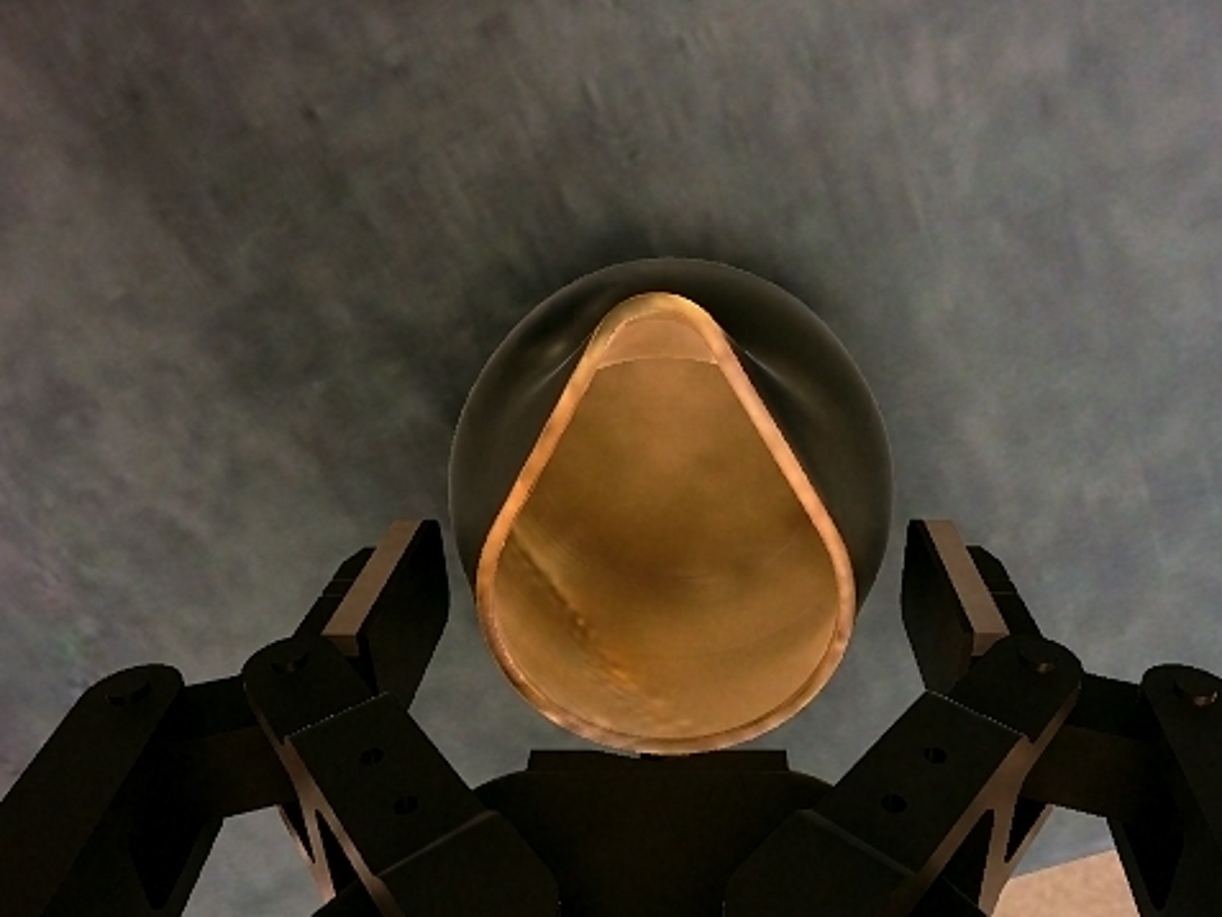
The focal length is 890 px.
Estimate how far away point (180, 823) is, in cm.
11.8
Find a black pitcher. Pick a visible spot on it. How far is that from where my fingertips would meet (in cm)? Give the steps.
Where the fingertips would meet: pixel (675, 546), depth ≈ 17.1 cm
Black pitcher: pixel (662, 439), depth ≈ 20.4 cm
Forward = object depth - fingertip depth = 20.4 - 17.1 = 3.3 cm
Right of the fingertips ≈ -0.4 cm
Down from the fingertips ≈ -2.1 cm
Total distance = √(forward² + right² + down²) = √(3.3² + (-0.4)² + (-2.1)²) = 3.9 cm
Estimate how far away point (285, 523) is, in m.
0.219
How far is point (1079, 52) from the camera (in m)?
0.173
